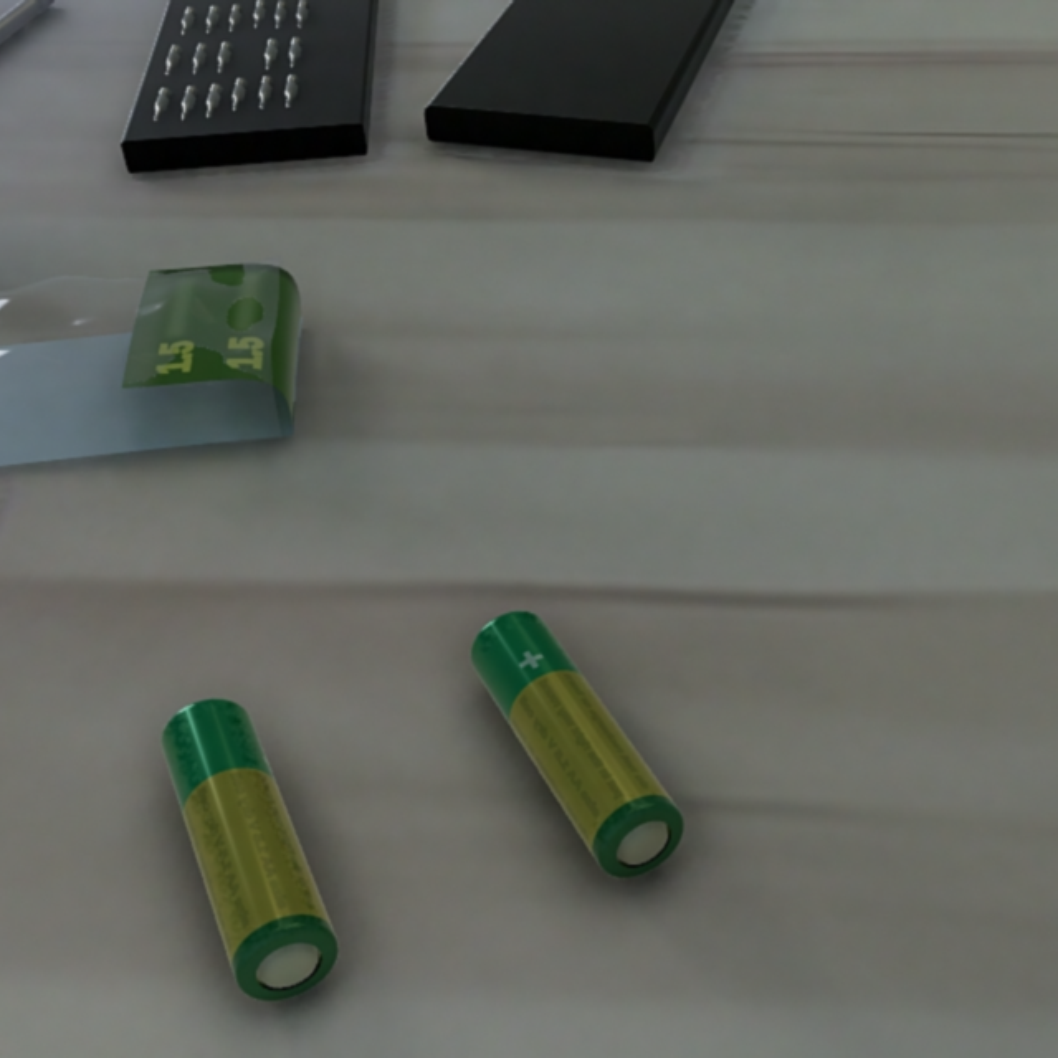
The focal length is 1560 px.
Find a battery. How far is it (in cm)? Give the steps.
Location: (612, 820)
Opposite edges: (539, 769), (611, 717)
Size in the image = √((611 − 539)² + (769 − 717)²) = 89 px
True size ≈ 1.3 cm
Depth = focal length × true size ÷ size in the image = 1560 × 1.3 ÷ 89 = 22.8 cm
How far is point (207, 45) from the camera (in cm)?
45.8
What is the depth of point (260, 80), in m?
0.436
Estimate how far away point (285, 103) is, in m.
0.423
